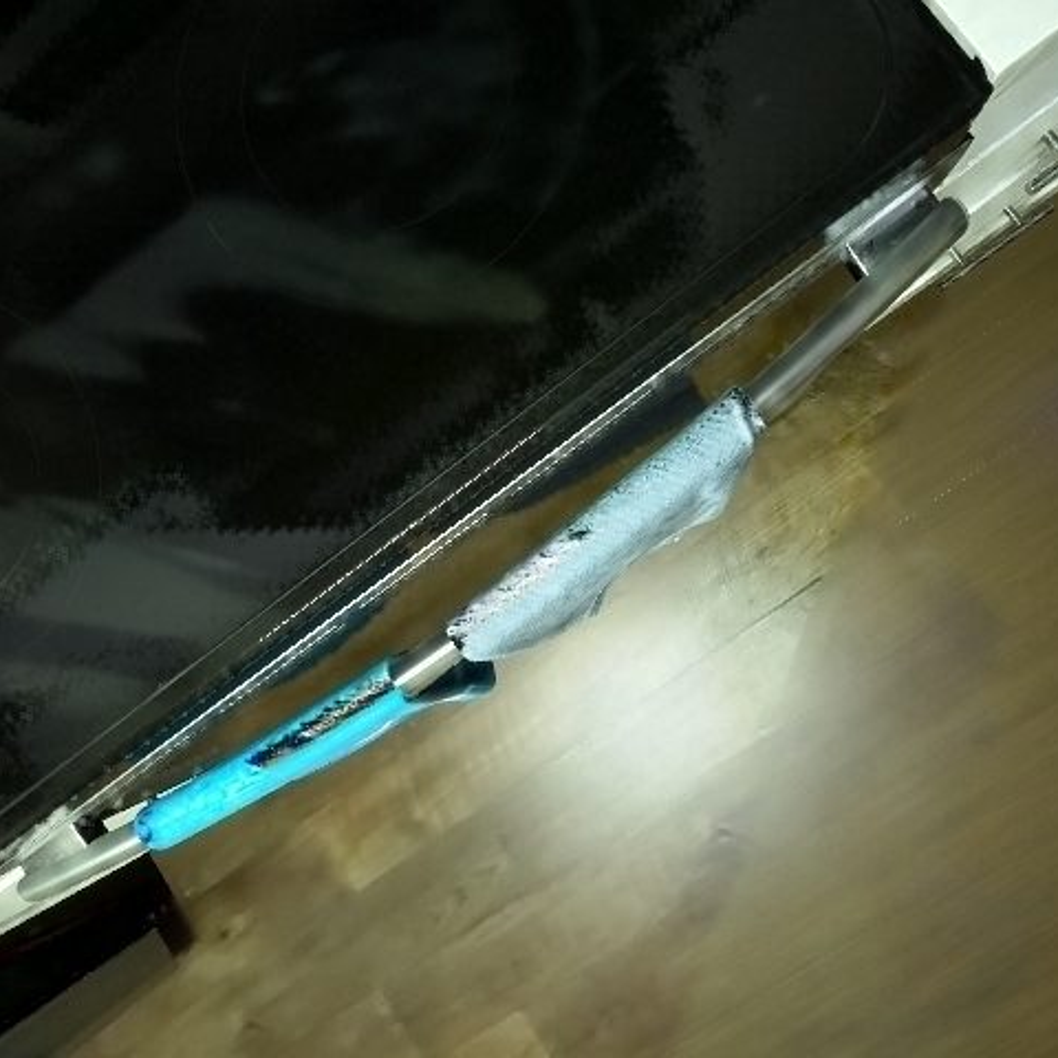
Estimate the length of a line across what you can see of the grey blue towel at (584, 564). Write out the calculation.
Real size ≈ 21.9 cm
Edge pixels: (469, 658), (763, 419)
Apparent size = sqrt((763 - 469)^2 + (658 - 419)^2) = 379 px
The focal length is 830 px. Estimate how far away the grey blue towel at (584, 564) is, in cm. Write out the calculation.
Depth = focal length * real size / apparent size = 830 * 21.9 / 379 = 48.0 cm
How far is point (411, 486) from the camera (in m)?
0.429
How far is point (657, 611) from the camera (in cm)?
131.2
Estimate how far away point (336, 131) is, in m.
0.436
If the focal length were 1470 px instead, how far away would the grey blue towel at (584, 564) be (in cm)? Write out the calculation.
Depth = focal length * real size / apparent size = 1470 * 21.9 / 379 = 84.9 cm
